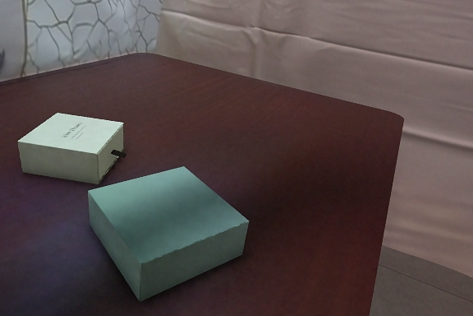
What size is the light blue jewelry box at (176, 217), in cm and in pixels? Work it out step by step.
True size ≈ 9.9 cm
Opposite edges: (106, 250), (220, 197)
Apparent size = √((220 − 106)² + (250 − 197)²) = 126 px
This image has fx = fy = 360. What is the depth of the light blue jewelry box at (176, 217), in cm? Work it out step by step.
Depth = focal length × true size ÷ apparent size = 360 × 9.9 ÷ 126 = 28.3 cm
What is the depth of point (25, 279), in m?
0.250
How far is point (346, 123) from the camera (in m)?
0.589
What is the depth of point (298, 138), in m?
0.513
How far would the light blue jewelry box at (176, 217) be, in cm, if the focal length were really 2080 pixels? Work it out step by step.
Depth = focal length × true size ÷ apparent size = 2080 × 9.9 ÷ 126 = 163.4 cm
